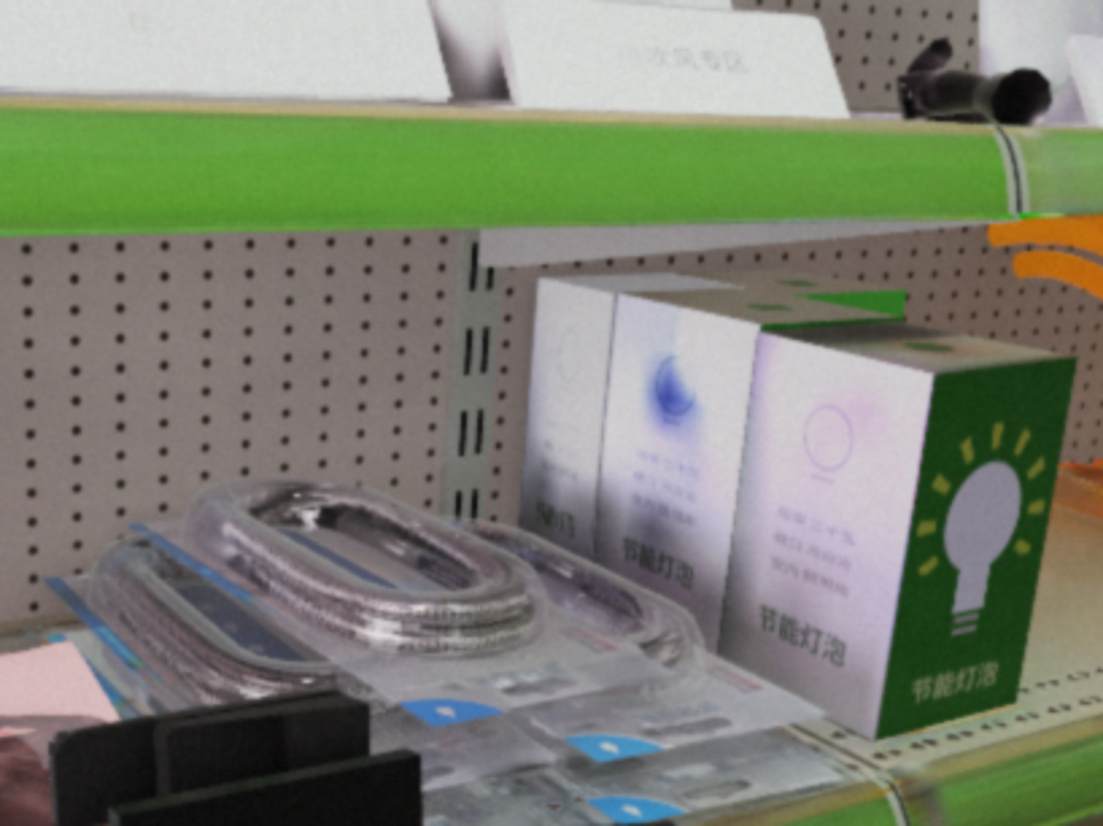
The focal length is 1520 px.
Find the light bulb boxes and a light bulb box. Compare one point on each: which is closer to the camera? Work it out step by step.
Light bulb boxes: pixel (667, 430), depth ~ 82.4 cm
Light bulb box: pixel (904, 514), depth ~ 68.4 cm
Depths: 68.4 < 82.4
Answer: light bulb box
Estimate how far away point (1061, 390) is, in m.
0.71
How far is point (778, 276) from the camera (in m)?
0.97
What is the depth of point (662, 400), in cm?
82.6
